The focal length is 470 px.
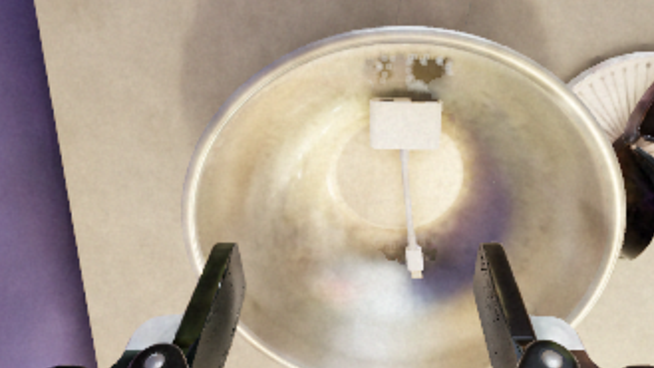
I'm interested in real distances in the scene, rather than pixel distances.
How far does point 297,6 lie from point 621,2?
161 mm

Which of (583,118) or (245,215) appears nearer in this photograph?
(583,118)

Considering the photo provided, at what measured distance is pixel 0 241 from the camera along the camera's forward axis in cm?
27.4

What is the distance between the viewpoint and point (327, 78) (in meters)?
0.226

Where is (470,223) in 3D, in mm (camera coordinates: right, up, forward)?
(89, -24, 278)

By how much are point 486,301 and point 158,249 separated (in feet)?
0.817

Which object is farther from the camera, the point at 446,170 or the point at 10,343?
the point at 10,343

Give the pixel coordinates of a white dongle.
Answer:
[398,116]

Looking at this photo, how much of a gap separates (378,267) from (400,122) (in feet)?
0.333

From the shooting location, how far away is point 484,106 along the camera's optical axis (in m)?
0.233

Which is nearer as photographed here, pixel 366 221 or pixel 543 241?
pixel 543 241

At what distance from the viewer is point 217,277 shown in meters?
0.134

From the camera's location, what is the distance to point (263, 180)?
26.0cm

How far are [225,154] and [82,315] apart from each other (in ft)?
0.732

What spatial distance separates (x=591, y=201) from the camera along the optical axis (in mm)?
202

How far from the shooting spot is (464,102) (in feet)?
0.782

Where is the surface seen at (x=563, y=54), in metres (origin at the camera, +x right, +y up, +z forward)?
(0.124, 0.067, 0.229)

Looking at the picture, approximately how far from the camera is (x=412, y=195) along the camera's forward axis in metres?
0.279
